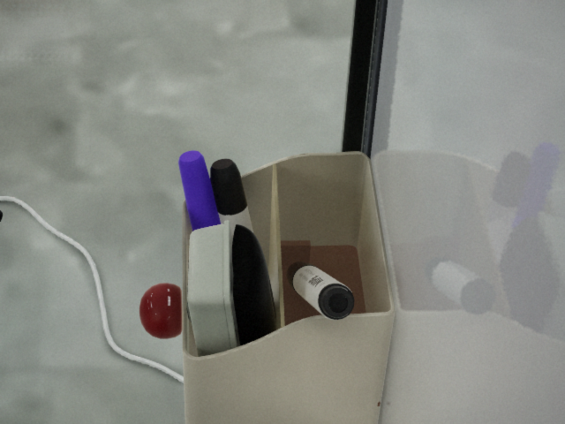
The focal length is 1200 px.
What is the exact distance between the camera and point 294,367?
60.1 centimetres

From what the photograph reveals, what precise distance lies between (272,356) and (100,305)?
1.299 meters

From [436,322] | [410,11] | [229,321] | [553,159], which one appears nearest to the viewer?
[553,159]

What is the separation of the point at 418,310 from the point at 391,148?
0.097 metres

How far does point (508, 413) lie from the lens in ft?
1.210

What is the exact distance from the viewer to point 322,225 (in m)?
0.697

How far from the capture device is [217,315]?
576 mm

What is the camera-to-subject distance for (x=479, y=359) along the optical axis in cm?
40.7

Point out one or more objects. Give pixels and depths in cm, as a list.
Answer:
- white marker pen (325, 296): 54.4 cm
- white power cord (30, 209): 199.7 cm
- red round magnet (165, 297): 64.4 cm

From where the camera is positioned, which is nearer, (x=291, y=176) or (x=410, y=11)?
(x=410, y=11)

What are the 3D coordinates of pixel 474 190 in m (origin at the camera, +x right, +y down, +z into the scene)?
(0.065, -0.007, 0.409)

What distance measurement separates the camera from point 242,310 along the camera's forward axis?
0.577m

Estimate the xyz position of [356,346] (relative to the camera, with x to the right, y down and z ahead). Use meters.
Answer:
(0.036, 0.066, 0.594)

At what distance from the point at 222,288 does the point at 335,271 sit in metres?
0.137

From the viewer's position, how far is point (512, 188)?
14.10 inches

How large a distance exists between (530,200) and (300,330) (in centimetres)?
25.7

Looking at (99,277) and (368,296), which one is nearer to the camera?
(368,296)

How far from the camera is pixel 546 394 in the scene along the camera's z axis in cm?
32.7
